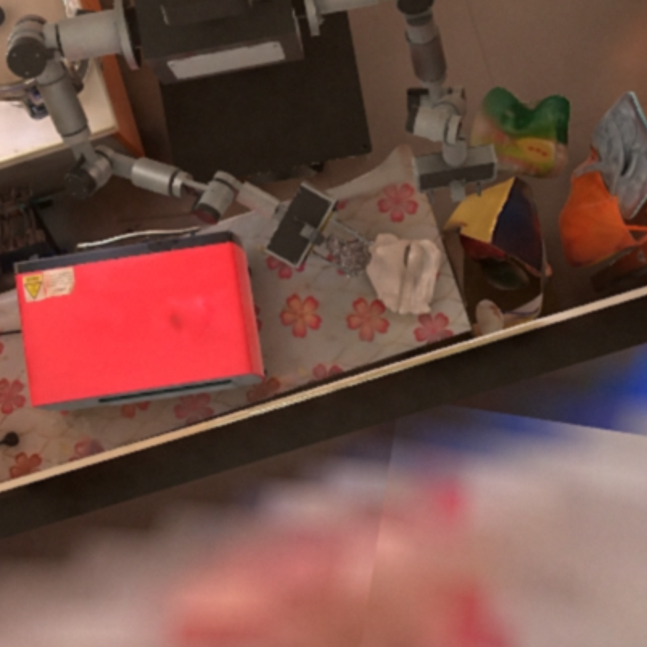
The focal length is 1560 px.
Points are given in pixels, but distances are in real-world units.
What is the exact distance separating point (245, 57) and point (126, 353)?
2.134 ft

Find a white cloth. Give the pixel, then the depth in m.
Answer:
[416,280], 3.444 m

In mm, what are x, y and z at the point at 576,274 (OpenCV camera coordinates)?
(682, -132, 4192)

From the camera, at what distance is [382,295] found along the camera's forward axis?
136.52 inches

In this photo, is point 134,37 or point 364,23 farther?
point 364,23

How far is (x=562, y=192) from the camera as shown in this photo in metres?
4.204

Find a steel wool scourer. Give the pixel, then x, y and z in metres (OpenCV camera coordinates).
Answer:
(345, 251), at (0.044, -0.144, 3.146)

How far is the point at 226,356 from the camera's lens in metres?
3.170

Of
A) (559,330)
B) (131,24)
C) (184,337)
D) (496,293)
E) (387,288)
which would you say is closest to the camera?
(131,24)

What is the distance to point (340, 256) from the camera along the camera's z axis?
3155 mm

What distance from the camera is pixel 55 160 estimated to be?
3852 millimetres

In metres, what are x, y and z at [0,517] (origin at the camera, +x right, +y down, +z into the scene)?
(-0.873, 0.525, 4.237)

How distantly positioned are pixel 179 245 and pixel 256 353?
10.91 inches

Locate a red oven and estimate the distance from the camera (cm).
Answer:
(173, 298), 318.1 cm

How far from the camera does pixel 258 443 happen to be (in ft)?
13.821

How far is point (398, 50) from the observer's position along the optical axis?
4.244m

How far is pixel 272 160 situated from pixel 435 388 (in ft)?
2.544

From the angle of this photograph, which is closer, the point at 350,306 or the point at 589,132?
the point at 350,306

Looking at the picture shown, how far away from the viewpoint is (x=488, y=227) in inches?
142.61

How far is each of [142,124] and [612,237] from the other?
139.5cm
